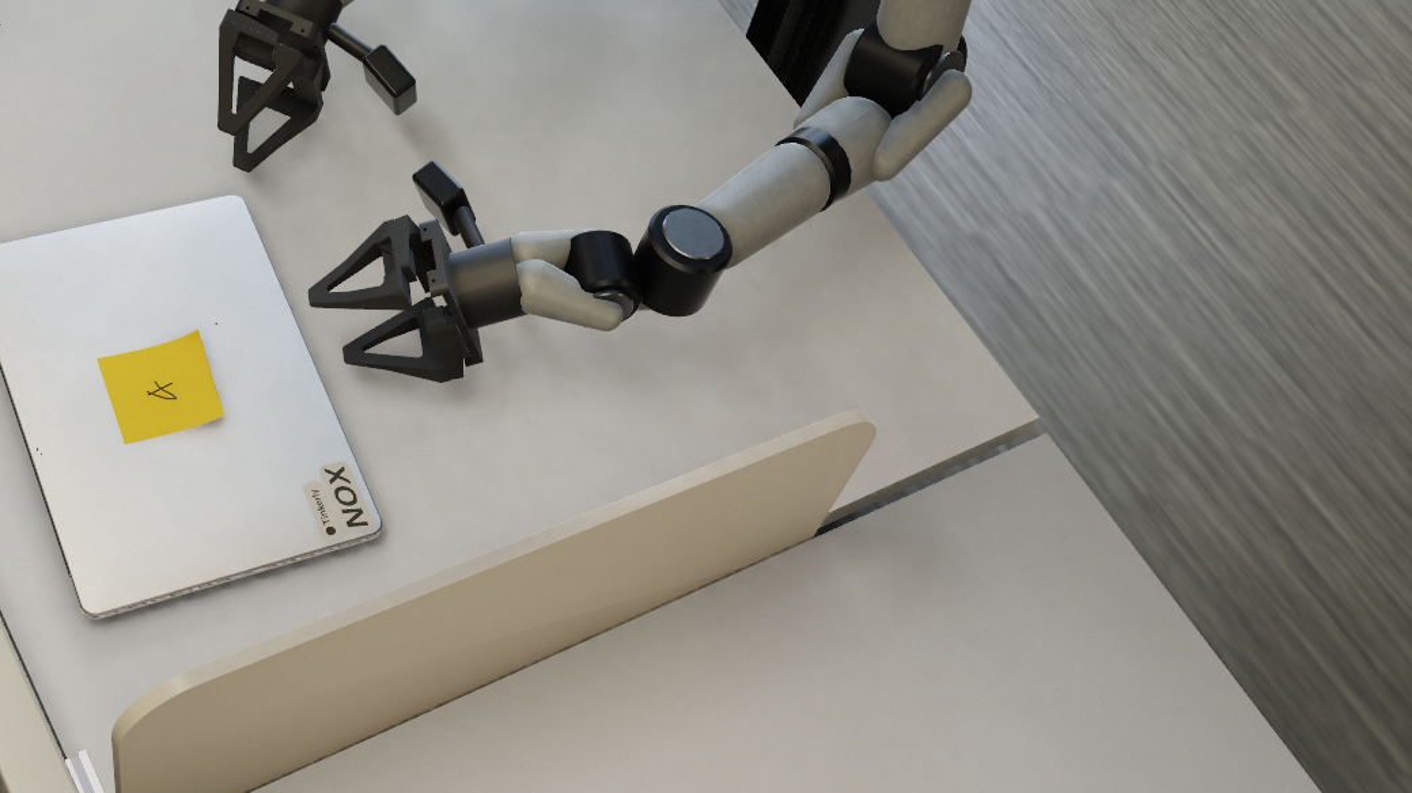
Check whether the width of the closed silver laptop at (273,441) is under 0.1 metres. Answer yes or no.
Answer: No.
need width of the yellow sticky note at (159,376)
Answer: 0.07 metres.
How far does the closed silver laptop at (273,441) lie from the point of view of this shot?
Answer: 1.24 metres.
